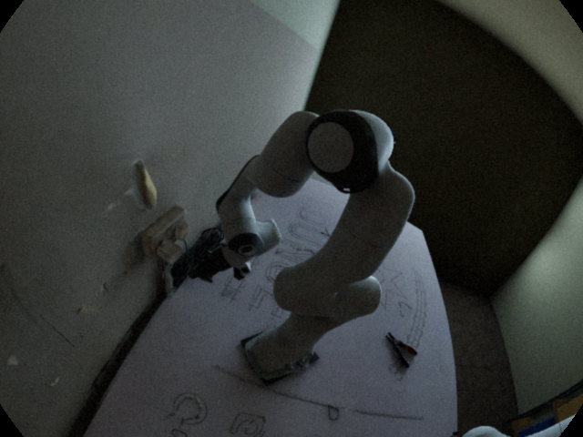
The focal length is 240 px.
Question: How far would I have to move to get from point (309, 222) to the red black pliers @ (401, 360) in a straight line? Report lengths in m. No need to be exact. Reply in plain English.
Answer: The estimated distance from the red black pliers @ (401, 360) to point (309, 222) is 0.83 m.

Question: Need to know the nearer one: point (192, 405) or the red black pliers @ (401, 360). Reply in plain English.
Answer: Weighing point (192, 405) against the red black pliers @ (401, 360) for camera distance, the nearer is point (192, 405).

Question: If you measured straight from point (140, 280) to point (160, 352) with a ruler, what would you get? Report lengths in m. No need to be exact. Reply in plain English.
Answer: The real-world distance between point (140, 280) and point (160, 352) is approximately 0.23 m.

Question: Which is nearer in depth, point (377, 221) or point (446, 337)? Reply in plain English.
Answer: Weighing point (377, 221) against point (446, 337) for camera distance, the nearer is point (377, 221).

